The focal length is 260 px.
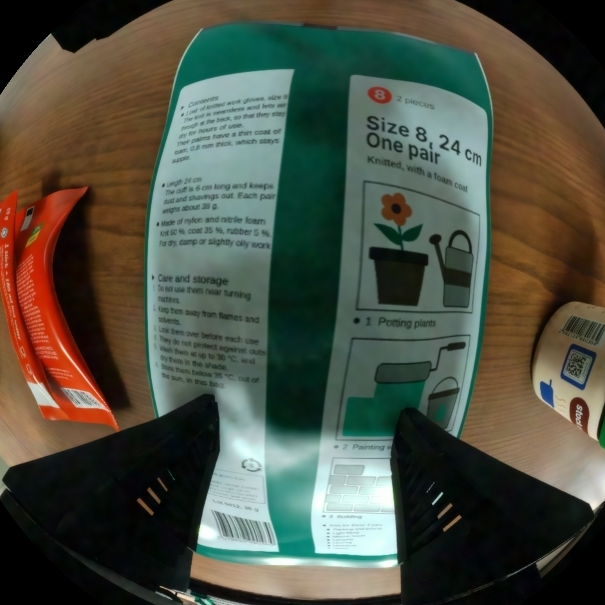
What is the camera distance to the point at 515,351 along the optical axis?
10.4 cm

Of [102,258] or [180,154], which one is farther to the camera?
[102,258]

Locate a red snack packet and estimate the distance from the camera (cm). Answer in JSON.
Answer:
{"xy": [35, 265], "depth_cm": 8.0}

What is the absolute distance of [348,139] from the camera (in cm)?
6.9

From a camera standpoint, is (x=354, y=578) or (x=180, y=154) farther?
(x=354, y=578)

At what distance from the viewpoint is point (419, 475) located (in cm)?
6.1

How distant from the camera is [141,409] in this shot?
123mm

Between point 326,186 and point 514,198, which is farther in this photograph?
point 514,198

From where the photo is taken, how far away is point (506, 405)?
0.358 ft

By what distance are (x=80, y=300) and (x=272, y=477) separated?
0.146 meters

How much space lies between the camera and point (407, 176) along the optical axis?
0.229 ft

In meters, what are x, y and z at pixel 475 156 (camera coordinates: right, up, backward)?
(0.065, 0.055, -0.070)

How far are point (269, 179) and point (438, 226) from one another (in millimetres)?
56

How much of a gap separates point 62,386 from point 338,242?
7.20 inches

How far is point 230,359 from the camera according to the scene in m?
0.081

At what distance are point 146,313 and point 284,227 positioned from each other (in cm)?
6.1

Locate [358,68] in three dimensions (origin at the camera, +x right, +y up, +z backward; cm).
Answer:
(2.0, 8.9, -6.6)

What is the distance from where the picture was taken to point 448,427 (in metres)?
0.081
